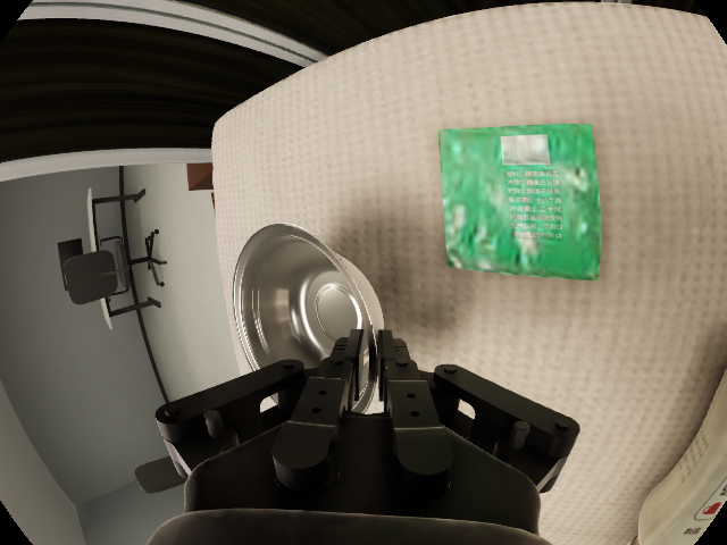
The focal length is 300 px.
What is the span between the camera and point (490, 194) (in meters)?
0.157

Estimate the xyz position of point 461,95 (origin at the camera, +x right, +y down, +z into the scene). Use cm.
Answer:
(6.3, -11.3, 15.9)

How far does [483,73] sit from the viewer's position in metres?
0.146

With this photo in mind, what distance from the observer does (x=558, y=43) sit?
0.113m

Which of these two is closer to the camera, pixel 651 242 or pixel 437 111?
pixel 651 242

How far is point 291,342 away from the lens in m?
0.221

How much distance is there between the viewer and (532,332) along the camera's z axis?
0.540 ft

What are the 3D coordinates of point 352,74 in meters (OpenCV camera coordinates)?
(-0.009, -0.158, 0.199)

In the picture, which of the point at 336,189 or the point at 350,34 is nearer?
the point at 336,189

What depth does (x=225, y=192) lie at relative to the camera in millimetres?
329

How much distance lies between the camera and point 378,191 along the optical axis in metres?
0.209

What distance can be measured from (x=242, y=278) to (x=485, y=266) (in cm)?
16.2

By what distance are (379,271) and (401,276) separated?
1.8 centimetres

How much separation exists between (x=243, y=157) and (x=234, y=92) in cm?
37.8

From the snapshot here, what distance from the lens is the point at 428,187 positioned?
0.187m

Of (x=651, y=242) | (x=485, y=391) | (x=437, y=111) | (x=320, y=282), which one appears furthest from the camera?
(x=320, y=282)

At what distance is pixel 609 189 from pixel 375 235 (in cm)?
16.3
